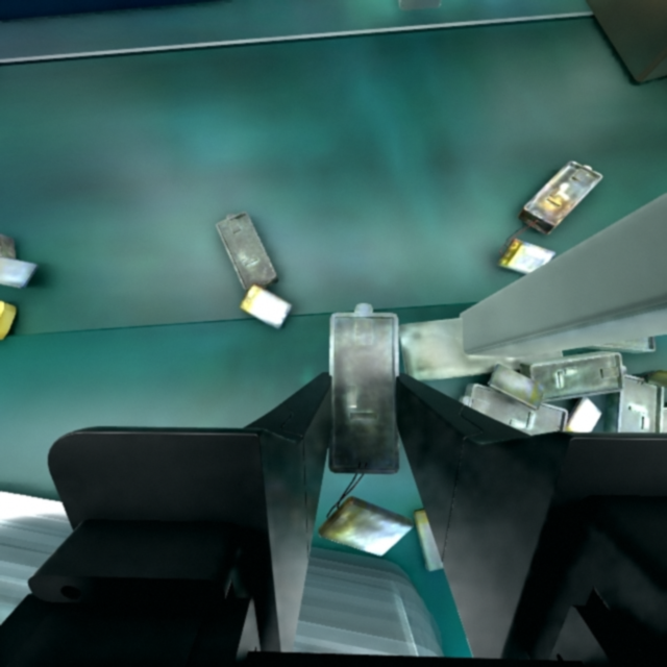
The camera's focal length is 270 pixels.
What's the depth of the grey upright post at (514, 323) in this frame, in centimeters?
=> about 13.3 centimeters
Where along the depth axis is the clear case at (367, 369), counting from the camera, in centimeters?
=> about 10.3 centimeters
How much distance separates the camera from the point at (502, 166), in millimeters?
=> about 222 millimeters
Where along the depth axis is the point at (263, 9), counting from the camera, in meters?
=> about 0.252 meters
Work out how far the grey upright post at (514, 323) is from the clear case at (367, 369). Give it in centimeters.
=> about 8.3 centimeters
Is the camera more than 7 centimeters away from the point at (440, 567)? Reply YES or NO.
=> YES
